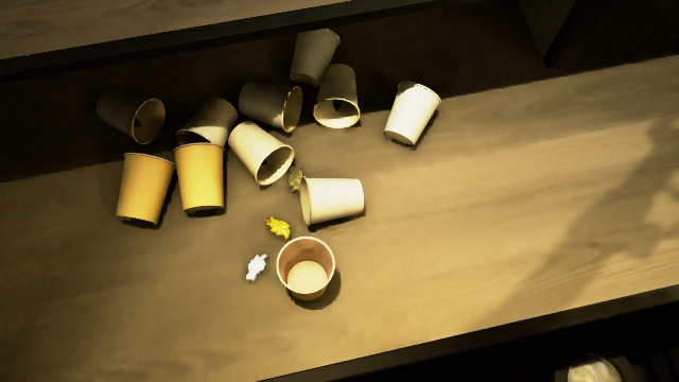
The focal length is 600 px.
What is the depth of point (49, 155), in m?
0.957
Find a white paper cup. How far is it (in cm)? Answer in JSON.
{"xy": [323, 198], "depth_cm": 87.1}
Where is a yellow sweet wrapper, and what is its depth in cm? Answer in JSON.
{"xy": [284, 232], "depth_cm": 90.4}
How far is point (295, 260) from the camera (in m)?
0.878
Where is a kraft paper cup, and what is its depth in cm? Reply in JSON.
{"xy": [198, 177], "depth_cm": 88.1}
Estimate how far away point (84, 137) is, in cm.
97.0
